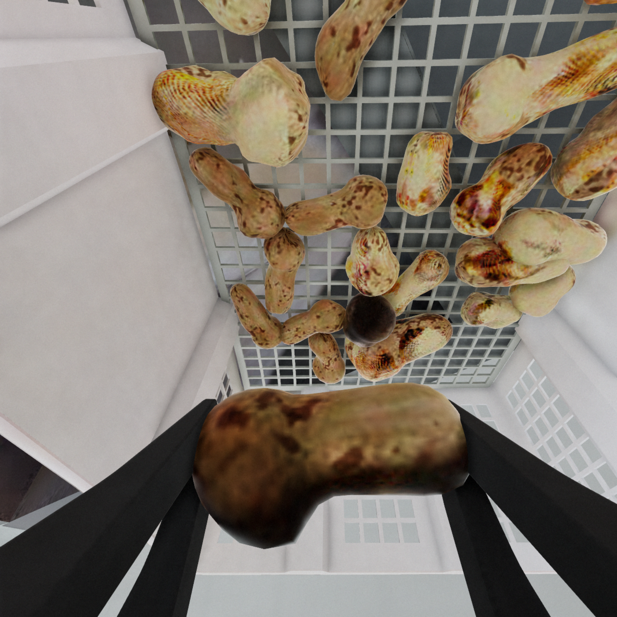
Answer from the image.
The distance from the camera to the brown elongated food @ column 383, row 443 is 6.6cm.
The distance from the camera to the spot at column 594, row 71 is 14.7cm.
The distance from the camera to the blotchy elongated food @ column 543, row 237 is 19.7cm.
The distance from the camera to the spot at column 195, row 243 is 23.8cm.
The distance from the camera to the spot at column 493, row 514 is 7.0cm.
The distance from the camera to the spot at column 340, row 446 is 6.8cm.
